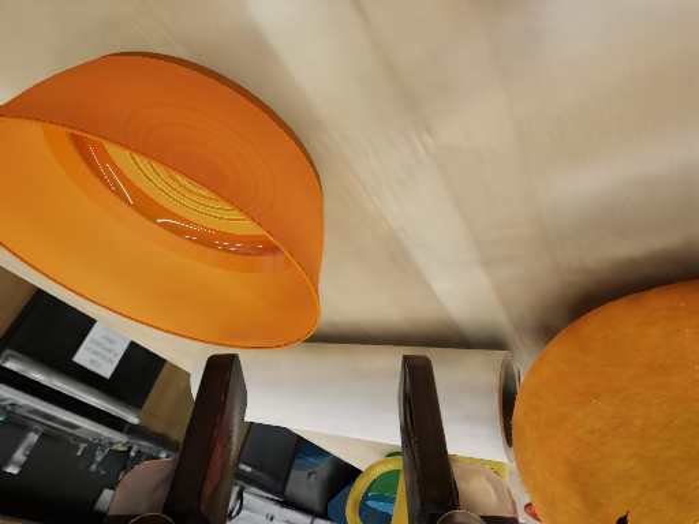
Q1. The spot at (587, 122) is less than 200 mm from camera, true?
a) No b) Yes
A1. b) Yes

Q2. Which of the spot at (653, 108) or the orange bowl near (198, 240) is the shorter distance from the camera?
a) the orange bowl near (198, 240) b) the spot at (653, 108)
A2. b) the spot at (653, 108)

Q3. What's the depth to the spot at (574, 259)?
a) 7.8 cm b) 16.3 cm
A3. b) 16.3 cm

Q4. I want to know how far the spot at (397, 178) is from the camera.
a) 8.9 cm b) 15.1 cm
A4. b) 15.1 cm

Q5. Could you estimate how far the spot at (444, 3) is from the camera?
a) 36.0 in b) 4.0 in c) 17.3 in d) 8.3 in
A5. b) 4.0 in

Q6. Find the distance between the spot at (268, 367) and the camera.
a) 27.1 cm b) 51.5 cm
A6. a) 27.1 cm

